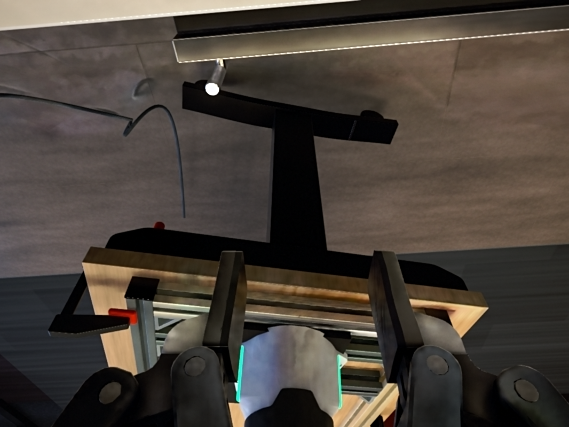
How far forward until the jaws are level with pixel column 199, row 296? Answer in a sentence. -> Pixel column 199, row 296 is 24 centimeters ahead.
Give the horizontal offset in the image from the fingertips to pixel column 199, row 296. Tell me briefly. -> Approximately 14 centimeters to the left.
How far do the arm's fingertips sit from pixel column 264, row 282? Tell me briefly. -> approx 41 centimeters
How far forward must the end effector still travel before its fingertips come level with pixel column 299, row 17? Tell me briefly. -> Close to 22 centimeters.
